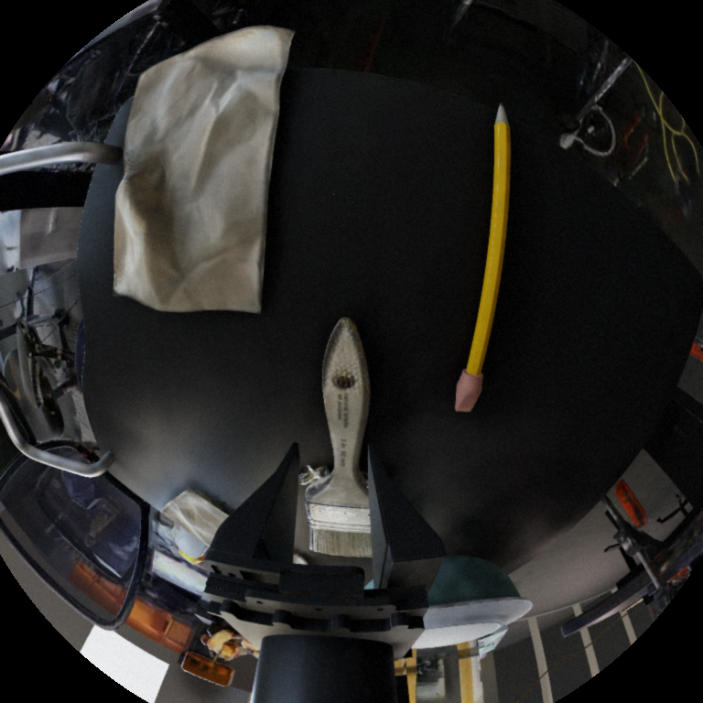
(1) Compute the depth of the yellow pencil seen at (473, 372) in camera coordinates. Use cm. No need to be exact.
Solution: ~13 centimeters
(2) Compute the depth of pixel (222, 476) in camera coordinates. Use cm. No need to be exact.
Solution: ~19 centimeters
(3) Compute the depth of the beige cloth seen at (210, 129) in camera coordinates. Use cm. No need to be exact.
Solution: ~10 centimeters
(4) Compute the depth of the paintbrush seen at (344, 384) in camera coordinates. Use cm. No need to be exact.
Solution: ~14 centimeters
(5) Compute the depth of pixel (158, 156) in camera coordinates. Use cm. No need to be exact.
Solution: ~11 centimeters
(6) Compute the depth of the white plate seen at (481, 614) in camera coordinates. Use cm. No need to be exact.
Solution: ~13 centimeters
